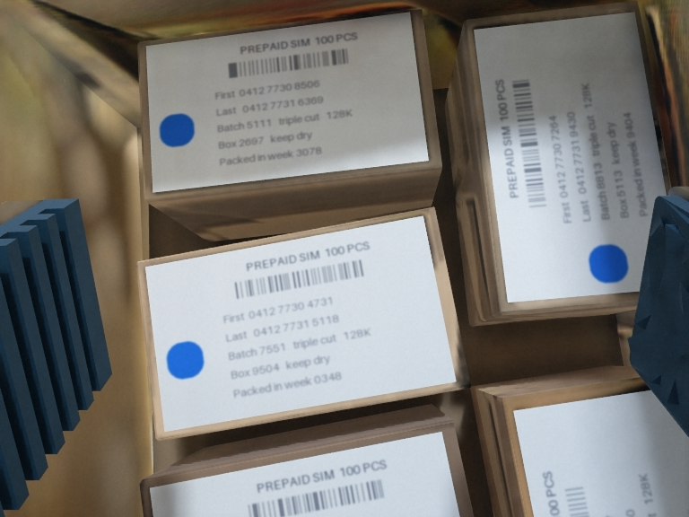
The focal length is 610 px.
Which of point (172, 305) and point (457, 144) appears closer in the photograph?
point (172, 305)

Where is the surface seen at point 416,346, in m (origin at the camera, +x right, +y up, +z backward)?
(0.019, -0.023, -0.157)

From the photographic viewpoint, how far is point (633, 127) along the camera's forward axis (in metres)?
0.163

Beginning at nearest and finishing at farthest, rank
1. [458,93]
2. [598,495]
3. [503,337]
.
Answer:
[598,495] → [458,93] → [503,337]

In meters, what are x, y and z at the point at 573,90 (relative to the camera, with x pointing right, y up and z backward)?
(0.062, 0.046, -0.165)

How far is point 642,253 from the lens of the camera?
0.516ft

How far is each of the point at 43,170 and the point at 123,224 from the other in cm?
5.0

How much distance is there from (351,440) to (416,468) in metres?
0.018

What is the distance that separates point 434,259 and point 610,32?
80mm

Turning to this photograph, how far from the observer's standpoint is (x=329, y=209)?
198 mm

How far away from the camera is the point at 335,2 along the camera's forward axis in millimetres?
166

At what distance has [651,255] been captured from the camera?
0.071 metres

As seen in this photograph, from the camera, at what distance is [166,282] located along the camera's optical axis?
0.165 metres

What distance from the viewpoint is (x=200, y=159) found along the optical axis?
0.170m

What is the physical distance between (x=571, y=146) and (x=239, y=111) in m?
0.091

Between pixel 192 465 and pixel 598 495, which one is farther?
pixel 192 465

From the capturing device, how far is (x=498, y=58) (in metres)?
0.168
